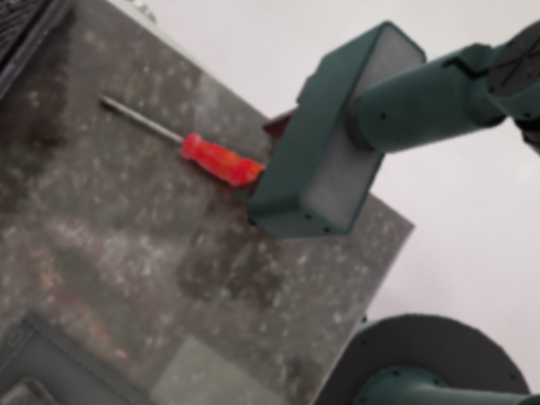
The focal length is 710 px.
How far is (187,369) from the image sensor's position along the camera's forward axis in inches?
24.28

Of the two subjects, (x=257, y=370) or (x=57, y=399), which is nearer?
(x=57, y=399)

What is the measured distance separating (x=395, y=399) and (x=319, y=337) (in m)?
0.680

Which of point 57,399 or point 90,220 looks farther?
point 90,220

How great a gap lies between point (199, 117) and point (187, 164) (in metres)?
0.048

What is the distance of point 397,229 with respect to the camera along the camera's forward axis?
27.97 inches

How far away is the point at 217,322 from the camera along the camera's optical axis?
0.634 metres

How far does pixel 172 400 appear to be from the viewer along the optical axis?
0.606 m

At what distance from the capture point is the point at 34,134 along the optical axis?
2.053 feet

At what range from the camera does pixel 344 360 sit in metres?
1.344

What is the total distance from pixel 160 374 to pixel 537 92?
0.398 m

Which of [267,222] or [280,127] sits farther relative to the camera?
[280,127]

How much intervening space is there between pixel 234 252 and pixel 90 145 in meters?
0.162

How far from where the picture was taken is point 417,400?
1.208 m

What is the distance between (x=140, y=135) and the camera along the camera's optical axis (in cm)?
65.5

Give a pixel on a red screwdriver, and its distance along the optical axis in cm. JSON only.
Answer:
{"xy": [232, 170], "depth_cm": 64.9}

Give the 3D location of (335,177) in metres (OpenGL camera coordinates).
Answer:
(0.042, 0.016, -0.464)

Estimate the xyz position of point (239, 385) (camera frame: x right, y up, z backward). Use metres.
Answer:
(-0.028, -0.163, -0.627)
